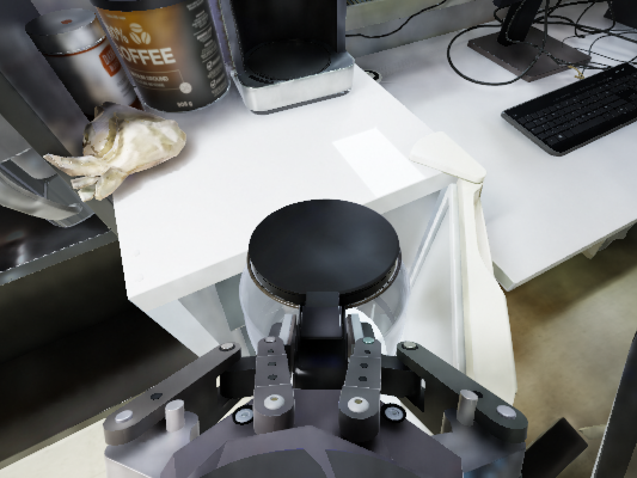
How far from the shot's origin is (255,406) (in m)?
0.09

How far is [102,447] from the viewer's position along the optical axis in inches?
39.06

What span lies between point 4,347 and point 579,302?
2020mm

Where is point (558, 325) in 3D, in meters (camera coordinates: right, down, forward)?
(0.886, 0.318, 1.148)

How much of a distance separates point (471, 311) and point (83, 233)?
607 millimetres

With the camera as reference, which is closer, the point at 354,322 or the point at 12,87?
the point at 354,322

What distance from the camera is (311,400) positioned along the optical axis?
0.367 ft

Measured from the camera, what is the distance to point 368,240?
241 mm

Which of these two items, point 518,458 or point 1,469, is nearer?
point 518,458

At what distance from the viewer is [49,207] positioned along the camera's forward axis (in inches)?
17.92

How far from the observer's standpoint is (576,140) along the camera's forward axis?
2.189 feet

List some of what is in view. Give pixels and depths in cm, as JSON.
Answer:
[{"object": "coffee tin", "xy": [181, 49], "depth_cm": 48.3}, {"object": "crumpled bag", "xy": [109, 140], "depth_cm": 42.7}, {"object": "small jar", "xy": [91, 66], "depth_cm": 45.3}]

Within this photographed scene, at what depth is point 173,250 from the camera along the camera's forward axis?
0.39 m

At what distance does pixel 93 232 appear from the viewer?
54.8cm

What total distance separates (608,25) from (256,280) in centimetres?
145.3

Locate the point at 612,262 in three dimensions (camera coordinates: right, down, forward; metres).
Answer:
(1.222, 0.096, 1.290)

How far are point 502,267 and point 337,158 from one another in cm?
31.8

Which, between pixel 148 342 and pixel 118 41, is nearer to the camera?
pixel 118 41
